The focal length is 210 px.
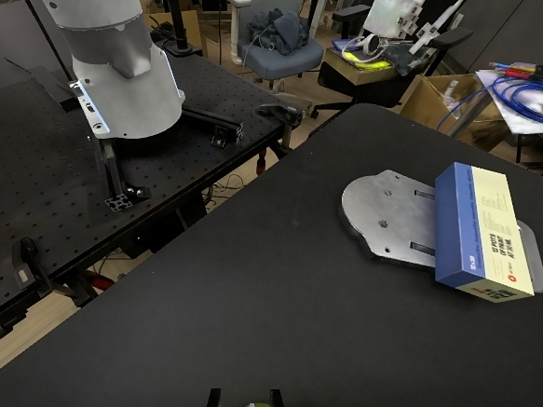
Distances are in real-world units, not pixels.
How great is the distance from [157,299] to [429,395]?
35.3cm

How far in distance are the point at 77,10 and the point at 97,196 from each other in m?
0.238

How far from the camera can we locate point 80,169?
356 mm

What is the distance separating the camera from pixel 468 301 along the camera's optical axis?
32.6 centimetres

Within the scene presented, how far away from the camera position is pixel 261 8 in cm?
153.5

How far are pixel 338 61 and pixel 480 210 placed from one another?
1267 millimetres

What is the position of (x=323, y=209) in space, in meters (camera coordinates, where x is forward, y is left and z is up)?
(0.398, -0.083, -0.017)

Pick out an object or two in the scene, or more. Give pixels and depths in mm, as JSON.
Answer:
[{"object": "silver metal plate", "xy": [386, 215], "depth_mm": 377}, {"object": "crumpled cloth", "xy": [279, 35], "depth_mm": 1378}]

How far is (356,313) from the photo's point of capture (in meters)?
0.294

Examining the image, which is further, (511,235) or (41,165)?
(41,165)

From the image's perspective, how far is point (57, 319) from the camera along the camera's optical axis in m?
0.795

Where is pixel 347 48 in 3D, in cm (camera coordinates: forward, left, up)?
(134.9, -38.1, 82.9)

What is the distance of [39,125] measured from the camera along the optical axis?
414 millimetres

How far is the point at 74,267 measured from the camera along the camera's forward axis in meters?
0.262

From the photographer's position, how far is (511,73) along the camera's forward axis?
791mm

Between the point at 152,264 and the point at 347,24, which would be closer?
the point at 152,264

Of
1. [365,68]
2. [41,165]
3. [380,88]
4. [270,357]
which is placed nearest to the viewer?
[270,357]

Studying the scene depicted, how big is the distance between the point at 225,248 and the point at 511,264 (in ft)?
1.198
